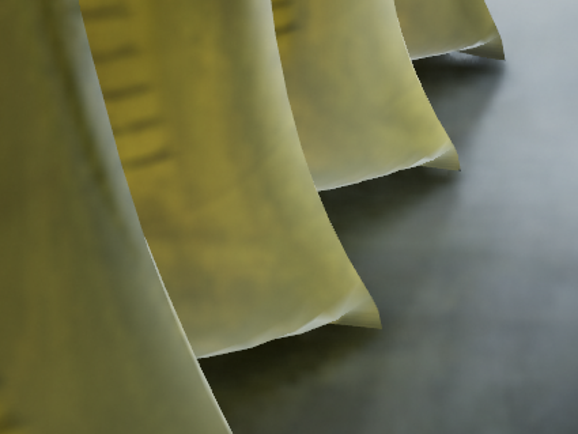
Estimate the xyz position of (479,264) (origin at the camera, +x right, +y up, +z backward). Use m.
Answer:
(0.042, -0.011, -0.308)

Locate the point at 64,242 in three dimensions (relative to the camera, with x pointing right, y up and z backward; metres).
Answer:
(-0.020, -0.002, -0.122)

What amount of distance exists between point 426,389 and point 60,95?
0.180 metres

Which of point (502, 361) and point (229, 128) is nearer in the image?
point (229, 128)

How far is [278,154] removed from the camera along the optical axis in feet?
0.701

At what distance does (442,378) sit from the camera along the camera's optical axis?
0.279 metres

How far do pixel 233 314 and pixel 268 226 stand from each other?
0.094 ft

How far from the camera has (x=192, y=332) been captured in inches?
10.04

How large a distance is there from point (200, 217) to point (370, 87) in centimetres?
7.1

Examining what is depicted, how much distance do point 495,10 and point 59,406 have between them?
0.927ft

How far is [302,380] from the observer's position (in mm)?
281

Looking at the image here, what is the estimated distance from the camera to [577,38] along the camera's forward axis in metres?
0.385

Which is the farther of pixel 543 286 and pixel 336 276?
pixel 543 286

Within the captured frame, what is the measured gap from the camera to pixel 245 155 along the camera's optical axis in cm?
20.6

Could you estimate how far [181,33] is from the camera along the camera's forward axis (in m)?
0.173

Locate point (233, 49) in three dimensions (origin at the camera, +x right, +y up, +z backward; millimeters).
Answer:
(-7, 22, -181)

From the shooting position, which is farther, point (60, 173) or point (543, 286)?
point (543, 286)

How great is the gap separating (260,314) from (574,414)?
0.065 metres

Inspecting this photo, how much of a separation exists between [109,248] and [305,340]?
6.50 inches

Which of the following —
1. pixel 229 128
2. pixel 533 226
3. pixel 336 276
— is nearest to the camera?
pixel 229 128

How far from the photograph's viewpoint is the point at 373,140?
0.298m

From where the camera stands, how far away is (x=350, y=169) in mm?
308

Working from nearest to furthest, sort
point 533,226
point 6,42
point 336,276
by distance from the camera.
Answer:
1. point 6,42
2. point 336,276
3. point 533,226
